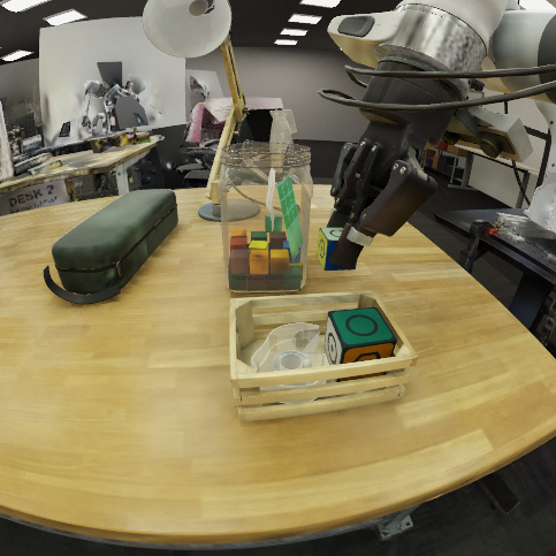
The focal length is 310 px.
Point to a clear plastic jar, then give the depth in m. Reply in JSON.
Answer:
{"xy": [257, 254], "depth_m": 0.397}

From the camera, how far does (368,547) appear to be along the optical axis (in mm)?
614

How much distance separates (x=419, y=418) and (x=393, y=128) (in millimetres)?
257

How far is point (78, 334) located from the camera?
34.5 centimetres

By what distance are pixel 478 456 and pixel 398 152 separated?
269mm

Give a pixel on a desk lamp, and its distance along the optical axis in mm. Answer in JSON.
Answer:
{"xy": [176, 14], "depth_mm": 409}

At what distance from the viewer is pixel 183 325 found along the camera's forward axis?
1.217ft

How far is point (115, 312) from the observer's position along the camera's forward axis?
0.39m

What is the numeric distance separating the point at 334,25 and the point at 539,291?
2.199 ft

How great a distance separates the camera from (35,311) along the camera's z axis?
1.245 feet

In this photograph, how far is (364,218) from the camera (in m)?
0.22

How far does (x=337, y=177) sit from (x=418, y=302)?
0.24 metres

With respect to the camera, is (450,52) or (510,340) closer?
(450,52)

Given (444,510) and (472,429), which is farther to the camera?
(444,510)

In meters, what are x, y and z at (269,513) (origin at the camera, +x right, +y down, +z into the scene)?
(-0.010, 0.173, 0.183)

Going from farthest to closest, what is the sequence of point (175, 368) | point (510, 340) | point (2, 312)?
1. point (2, 312)
2. point (510, 340)
3. point (175, 368)

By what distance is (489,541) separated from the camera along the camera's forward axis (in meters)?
0.54

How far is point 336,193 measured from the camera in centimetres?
28.4

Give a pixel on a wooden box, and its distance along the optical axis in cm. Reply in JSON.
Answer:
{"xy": [260, 401], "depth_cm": 24.3}

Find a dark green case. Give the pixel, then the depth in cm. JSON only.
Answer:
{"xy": [123, 237], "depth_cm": 42.0}

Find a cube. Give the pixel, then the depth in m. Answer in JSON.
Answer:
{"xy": [324, 256], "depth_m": 0.268}

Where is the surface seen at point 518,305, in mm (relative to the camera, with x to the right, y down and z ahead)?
(569, 64, 581)
